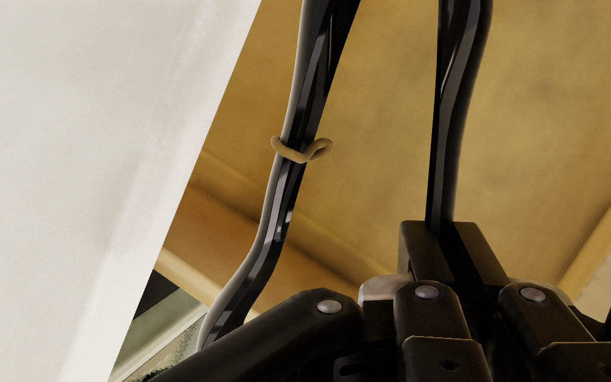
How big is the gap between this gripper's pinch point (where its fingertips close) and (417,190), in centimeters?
19.7

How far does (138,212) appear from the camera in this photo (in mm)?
242

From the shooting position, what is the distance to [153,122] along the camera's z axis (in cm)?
22.5

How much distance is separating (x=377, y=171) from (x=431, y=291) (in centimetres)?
25.1

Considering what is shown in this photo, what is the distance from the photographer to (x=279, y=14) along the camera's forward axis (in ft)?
1.25

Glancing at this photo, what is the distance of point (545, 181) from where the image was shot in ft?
1.11

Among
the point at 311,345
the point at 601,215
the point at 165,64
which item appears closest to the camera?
the point at 311,345

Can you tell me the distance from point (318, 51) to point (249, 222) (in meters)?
0.25

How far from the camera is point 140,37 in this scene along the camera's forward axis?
22.0cm

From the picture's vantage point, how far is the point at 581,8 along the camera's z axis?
1.047 ft

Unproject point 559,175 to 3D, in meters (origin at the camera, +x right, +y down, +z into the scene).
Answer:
(0.126, -0.008, 0.336)

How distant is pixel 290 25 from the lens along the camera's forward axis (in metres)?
0.38

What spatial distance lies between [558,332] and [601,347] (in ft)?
0.04

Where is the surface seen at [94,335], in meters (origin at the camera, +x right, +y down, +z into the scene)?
(-0.083, 0.056, 0.264)

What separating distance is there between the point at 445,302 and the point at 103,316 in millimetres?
177

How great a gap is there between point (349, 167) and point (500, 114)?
0.284 ft

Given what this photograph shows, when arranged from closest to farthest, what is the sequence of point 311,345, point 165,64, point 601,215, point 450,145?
point 311,345, point 450,145, point 165,64, point 601,215

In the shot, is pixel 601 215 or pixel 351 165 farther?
pixel 351 165

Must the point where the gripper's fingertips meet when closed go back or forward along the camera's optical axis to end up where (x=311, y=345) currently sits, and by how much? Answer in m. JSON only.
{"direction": "back", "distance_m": 0.061}

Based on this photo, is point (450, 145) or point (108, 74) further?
point (108, 74)

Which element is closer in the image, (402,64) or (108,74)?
(108,74)

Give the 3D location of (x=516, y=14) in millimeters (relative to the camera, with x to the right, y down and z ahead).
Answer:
(103, -86, 331)

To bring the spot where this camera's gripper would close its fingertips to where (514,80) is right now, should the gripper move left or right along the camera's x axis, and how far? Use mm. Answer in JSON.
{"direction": "right", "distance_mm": 71}

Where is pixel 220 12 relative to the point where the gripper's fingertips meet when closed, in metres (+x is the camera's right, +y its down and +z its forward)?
(-0.061, -0.075, 0.048)

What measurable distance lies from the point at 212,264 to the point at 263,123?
0.10 m

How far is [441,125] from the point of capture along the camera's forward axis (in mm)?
157

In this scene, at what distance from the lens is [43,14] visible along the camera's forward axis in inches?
9.13
